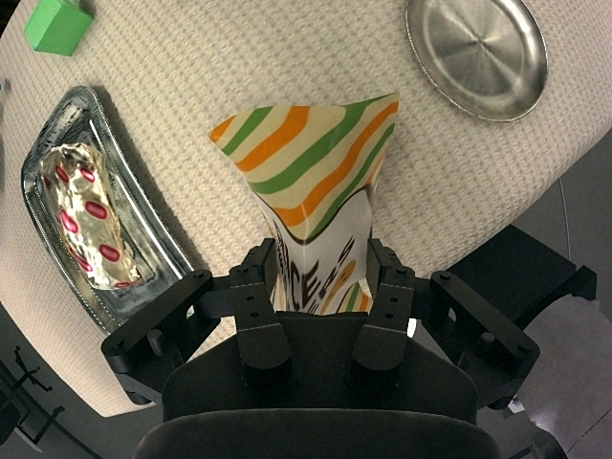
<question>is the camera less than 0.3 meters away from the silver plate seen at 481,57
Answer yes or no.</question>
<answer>Yes</answer>
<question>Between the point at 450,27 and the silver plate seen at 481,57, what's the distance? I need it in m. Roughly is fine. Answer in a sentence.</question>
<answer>The silver plate seen at 481,57 lies at a distance from the point at 450,27 of about 0.03 meters.</answer>
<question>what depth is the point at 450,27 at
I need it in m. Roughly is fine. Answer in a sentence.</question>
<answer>Looking through the camera, the point at 450,27 is about 0.15 meters away.</answer>
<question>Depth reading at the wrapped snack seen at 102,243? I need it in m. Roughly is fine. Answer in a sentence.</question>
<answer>The wrapped snack seen at 102,243 lies at roughly 0.19 meters from the camera.</answer>
